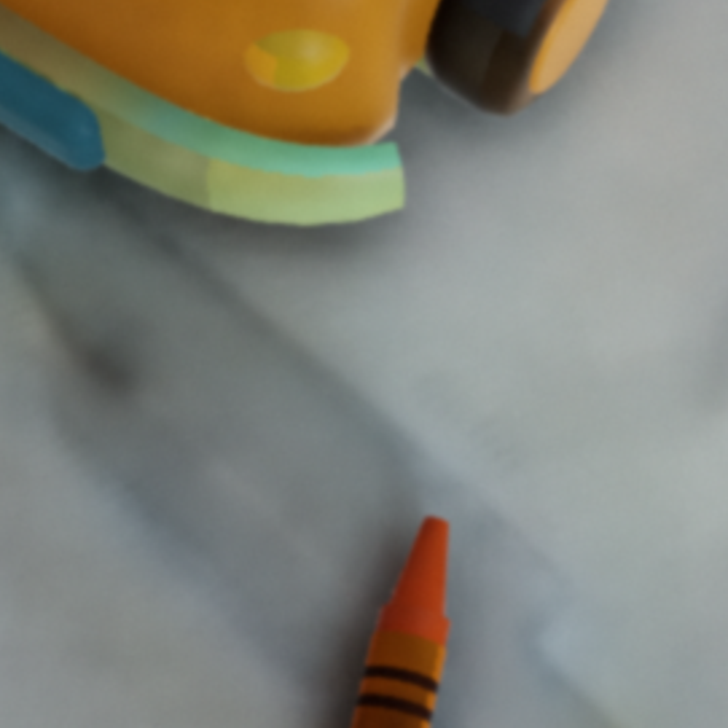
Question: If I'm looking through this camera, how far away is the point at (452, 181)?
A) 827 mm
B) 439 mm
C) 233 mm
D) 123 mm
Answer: C

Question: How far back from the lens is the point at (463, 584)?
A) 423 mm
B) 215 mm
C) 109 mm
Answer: B

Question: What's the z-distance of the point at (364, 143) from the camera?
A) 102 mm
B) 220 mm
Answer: B

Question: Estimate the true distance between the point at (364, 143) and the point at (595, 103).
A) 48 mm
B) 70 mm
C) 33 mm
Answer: C

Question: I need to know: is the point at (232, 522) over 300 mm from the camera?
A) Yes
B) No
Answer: B

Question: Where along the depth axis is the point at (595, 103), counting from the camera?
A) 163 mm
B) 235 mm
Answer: B

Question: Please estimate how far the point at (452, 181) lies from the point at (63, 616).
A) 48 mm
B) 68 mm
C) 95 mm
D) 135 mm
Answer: B

